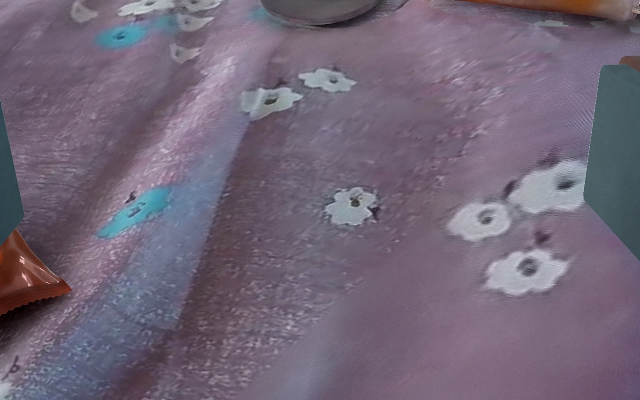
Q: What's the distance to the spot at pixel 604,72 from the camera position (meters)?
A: 0.092 metres
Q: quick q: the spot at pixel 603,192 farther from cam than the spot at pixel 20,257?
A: No
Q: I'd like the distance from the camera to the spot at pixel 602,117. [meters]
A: 0.093 metres
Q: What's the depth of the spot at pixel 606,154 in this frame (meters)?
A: 0.092 metres
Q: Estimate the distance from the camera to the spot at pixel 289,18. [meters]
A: 0.374 metres
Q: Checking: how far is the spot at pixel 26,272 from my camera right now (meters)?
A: 0.235 metres
